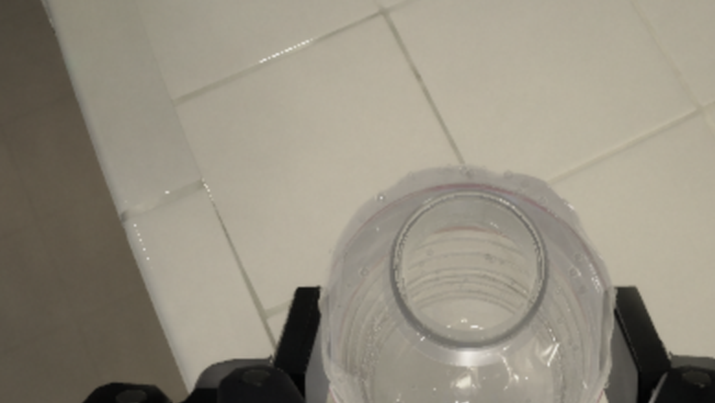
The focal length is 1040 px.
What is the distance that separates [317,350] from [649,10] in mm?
357

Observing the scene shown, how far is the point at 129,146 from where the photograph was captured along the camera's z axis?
0.49 m

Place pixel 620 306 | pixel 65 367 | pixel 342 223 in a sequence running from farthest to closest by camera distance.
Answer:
pixel 65 367 → pixel 342 223 → pixel 620 306

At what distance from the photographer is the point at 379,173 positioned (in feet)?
1.58

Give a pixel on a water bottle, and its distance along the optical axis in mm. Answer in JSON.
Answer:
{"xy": [511, 291], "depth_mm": 321}

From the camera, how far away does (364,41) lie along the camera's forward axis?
0.50 meters

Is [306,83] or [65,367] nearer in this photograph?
[306,83]

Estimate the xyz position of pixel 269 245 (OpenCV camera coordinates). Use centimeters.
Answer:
(-4.0, 2.0, 47.5)

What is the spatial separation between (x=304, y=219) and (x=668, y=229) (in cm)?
16.5

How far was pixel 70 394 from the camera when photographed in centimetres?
138.7

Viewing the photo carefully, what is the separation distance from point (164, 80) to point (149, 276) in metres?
0.10

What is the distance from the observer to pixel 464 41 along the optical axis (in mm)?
496

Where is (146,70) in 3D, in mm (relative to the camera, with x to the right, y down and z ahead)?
(-100, -62, 503)

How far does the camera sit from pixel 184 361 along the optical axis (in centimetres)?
46.2

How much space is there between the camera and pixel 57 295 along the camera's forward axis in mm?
1425

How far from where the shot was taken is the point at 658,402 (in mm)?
159

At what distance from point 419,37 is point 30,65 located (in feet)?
3.75
